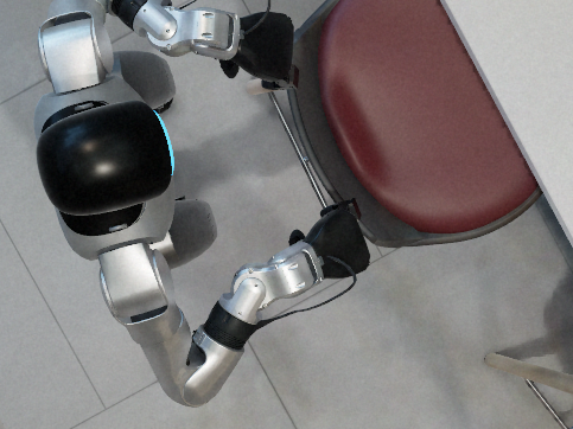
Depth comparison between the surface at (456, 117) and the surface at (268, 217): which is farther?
the surface at (268, 217)
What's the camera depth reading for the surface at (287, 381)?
2.93 metres
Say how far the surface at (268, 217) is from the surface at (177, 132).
0.24 metres
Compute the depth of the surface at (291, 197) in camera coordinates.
2.93 metres
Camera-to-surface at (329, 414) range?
2.93 metres
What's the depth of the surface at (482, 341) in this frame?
2.94 metres
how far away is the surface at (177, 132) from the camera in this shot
2.92 metres
